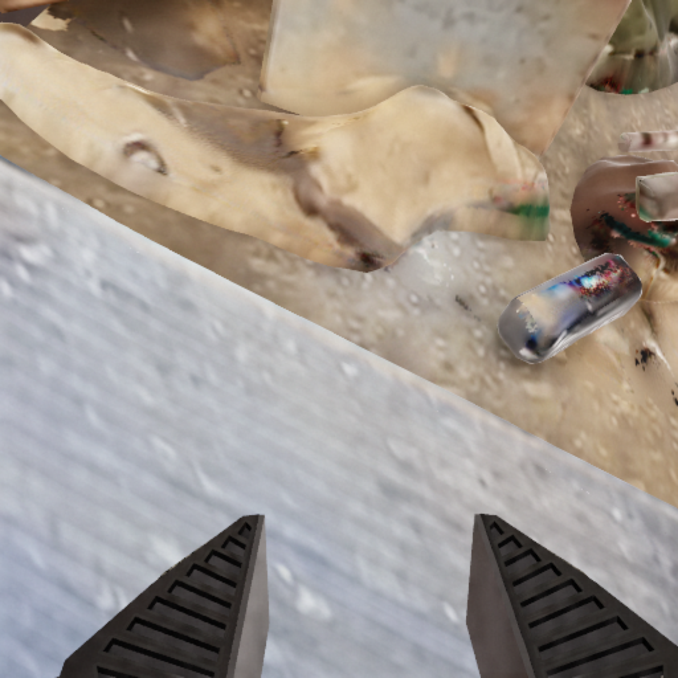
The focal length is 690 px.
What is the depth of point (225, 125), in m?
0.434
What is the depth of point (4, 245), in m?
0.298
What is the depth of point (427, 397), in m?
0.306
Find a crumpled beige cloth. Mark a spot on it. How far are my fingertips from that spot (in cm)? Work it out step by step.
Where the fingertips would meet: pixel (368, 566), depth ≈ 14.2 cm
Crumpled beige cloth: pixel (225, 164), depth ≈ 41.1 cm
Forward = object depth - fingertip depth = 41.1 - 14.2 = 26.9 cm
Right of the fingertips ≈ -7.4 cm
Down from the fingertips ≈ -15.1 cm
Total distance = √(forward² + right² + down²) = √(26.9² + (-7.4)² + (-15.1)²) = 31.7 cm
